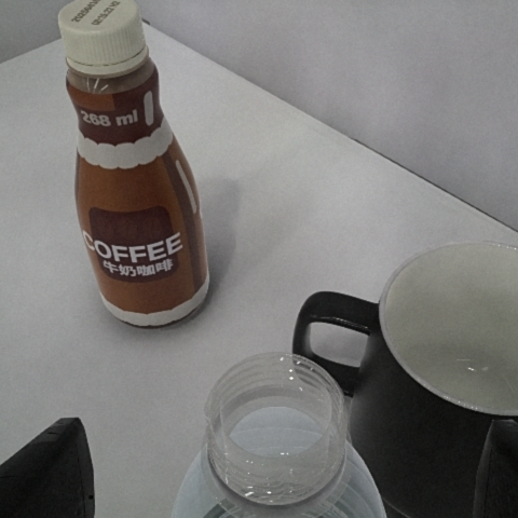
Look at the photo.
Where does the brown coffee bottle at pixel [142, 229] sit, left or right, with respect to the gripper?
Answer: Left
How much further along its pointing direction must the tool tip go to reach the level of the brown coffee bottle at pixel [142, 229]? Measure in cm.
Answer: 19.2 centimeters
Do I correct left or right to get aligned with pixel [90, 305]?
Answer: Left
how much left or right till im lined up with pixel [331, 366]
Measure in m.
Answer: 0.021 meters to the right
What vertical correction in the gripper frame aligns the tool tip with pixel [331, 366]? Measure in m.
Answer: 0.073 meters down
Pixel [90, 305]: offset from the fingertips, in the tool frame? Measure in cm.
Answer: 10.8 centimeters to the left, 7.1 centimeters down and 24.4 centimeters forward
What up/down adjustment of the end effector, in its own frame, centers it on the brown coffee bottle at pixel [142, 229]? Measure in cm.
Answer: 1.2 centimeters down
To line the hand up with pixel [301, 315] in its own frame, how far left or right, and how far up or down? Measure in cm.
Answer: 0.6 centimeters to the right and 3.8 centimeters down
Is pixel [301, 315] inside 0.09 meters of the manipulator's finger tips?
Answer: Nope
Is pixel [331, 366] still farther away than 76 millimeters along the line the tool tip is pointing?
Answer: Yep
